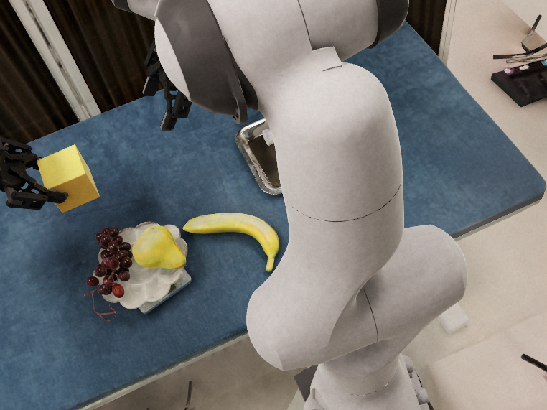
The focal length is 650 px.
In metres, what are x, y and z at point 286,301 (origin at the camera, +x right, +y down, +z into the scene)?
(0.014, 0.098, 0.657)

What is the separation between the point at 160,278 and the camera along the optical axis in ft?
3.68

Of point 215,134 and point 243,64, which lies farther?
point 215,134

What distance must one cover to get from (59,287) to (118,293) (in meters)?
0.16

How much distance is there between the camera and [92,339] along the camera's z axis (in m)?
1.12

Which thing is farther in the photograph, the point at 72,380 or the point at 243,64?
the point at 72,380

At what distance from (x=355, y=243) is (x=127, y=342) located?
658 millimetres

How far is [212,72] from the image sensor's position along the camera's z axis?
1.640 ft

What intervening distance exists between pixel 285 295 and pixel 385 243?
0.421 ft

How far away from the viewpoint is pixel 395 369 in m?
0.85

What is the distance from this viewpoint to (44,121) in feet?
4.88

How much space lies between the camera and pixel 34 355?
1.11 meters

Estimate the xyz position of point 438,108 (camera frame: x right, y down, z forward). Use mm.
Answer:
(335, -196, 1307)

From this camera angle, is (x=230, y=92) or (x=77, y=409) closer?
(x=230, y=92)

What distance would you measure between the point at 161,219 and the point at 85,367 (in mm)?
306

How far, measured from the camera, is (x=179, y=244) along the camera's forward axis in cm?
115.9

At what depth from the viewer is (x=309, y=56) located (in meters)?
0.51
